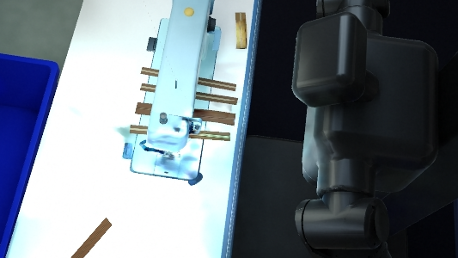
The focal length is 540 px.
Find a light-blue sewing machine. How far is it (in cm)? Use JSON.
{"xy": [172, 57], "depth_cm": 130.3}
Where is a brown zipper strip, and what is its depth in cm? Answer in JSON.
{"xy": [218, 119], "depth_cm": 147.3}
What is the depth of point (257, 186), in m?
1.861
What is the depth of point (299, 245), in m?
1.790
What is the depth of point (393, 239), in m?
1.819
